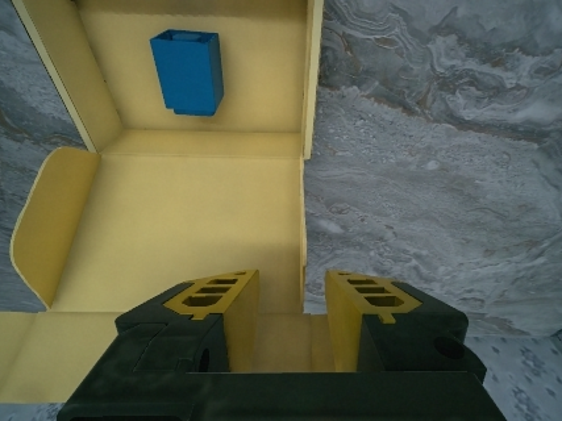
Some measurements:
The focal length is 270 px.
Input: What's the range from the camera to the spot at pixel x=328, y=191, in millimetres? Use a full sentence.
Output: Along the camera's viewing axis, the spot at pixel x=328, y=191 is 263 mm out.
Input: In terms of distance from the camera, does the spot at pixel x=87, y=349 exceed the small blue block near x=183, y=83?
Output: Nope.
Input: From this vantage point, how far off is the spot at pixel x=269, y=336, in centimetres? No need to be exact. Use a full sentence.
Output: Along the camera's viewing axis, the spot at pixel x=269, y=336 is 14 cm out.
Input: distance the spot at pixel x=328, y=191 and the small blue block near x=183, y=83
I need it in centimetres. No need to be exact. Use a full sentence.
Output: A straight line from the spot at pixel x=328, y=191 to the small blue block near x=183, y=83 would be 15 cm long.
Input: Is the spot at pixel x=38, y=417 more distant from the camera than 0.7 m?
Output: Nope.
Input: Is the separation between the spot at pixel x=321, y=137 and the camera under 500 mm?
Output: Yep.
